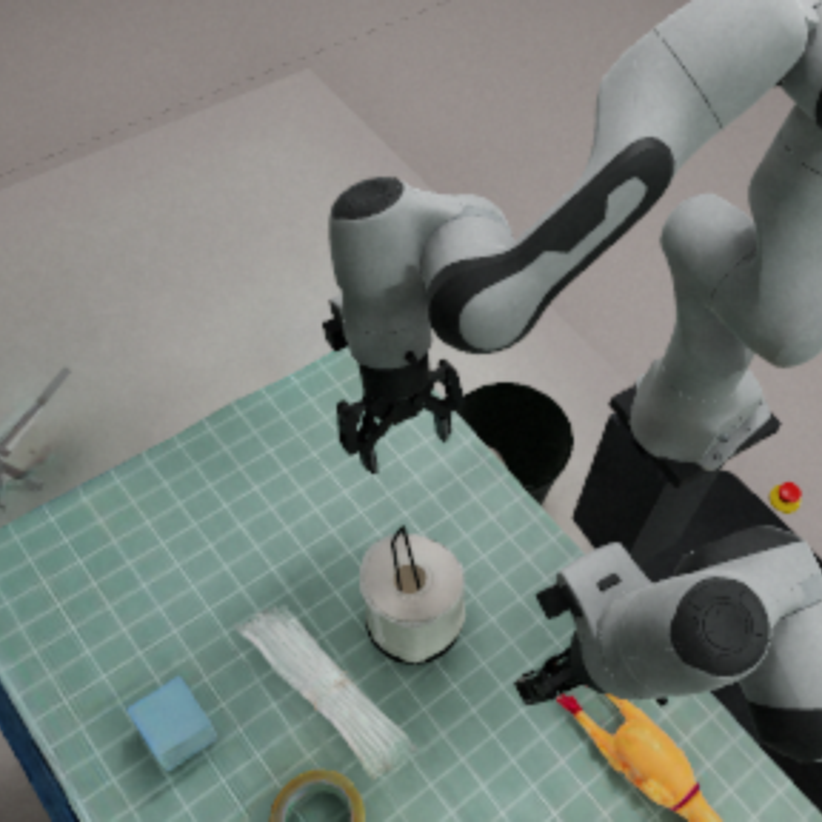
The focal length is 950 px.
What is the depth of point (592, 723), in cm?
117.4
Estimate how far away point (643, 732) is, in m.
1.142
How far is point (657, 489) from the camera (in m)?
1.431
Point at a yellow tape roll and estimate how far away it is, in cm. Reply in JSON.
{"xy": [306, 786], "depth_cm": 108.4}
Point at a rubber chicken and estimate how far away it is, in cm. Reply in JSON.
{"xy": [640, 757], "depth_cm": 112.7}
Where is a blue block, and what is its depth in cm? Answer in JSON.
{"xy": [169, 723], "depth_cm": 108.2}
